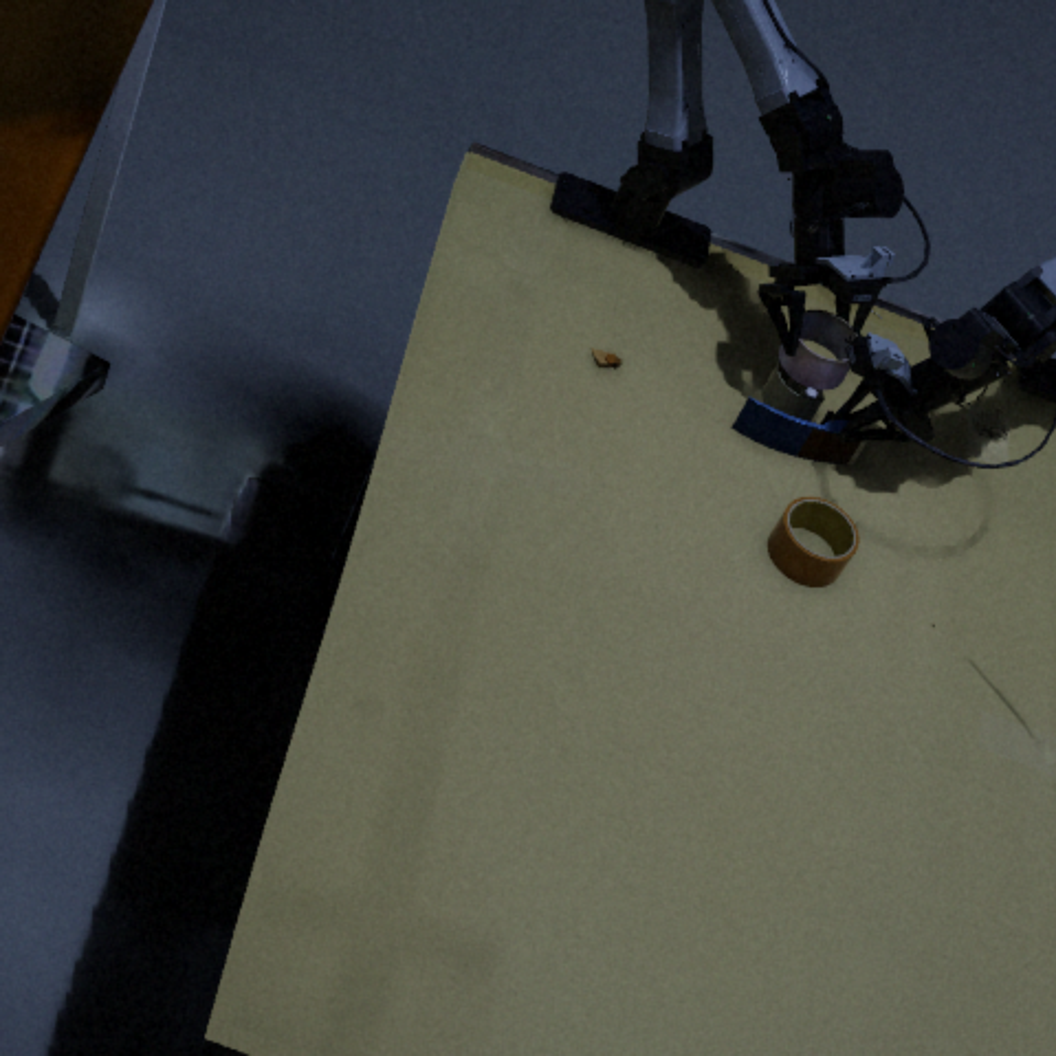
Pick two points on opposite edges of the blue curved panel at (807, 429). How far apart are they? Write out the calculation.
True size ~ 12.7 cm
Opposite edges: (763, 400), (853, 461)
Size in pixels = sqrt((853 - 763)**2 + (461 - 400)**2) = 109 px
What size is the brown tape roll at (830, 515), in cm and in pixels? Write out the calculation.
True size ~ 10.1 cm
Opposite edges: (788, 578), (837, 506)
Size in pixels = sqrt((837 - 788)**2 + (578 - 506)**2) = 87 px
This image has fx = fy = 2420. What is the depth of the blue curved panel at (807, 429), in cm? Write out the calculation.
Distance from the camera = focal length * true size / size in pixels = 2420 * 12.7 / 109 = 282.0 cm
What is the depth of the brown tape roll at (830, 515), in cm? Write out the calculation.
Distance from the camera = focal length * true size / size in pixels = 2420 * 10.1 / 87 = 280.9 cm
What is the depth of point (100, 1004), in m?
2.979
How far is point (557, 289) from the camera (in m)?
2.816
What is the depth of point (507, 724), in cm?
239.4
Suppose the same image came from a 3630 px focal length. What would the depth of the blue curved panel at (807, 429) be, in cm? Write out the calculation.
Distance from the camera = focal length * true size / size in pixels = 3630 * 12.7 / 109 = 422.9 cm
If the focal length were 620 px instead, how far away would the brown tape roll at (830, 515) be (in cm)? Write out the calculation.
Distance from the camera = focal length * true size / size in pixels = 620 * 10.1 / 87 = 72.0 cm
